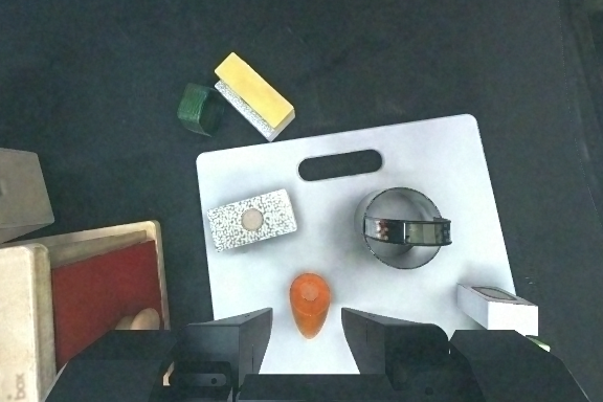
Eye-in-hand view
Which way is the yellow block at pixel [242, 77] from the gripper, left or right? left
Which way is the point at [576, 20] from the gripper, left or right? right
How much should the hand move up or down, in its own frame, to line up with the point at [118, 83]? up: 20.0 centimeters
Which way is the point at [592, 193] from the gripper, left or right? right
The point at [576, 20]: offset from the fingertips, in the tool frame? right: 28.0 centimeters, up: 26.5 centimeters, forward: 5.0 centimeters
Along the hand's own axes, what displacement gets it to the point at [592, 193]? right: 27.7 centimeters, up: 8.8 centimeters, forward: 4.7 centimeters
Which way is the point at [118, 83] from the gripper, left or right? left
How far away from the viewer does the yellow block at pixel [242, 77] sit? 20.5 centimeters
